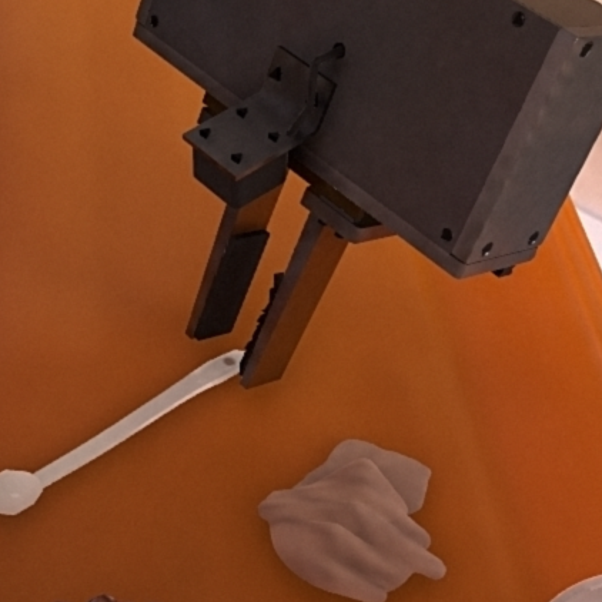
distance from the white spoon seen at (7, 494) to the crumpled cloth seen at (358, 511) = 4.7 in
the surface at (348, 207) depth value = 17.9 in
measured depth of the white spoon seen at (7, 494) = 18.2 in
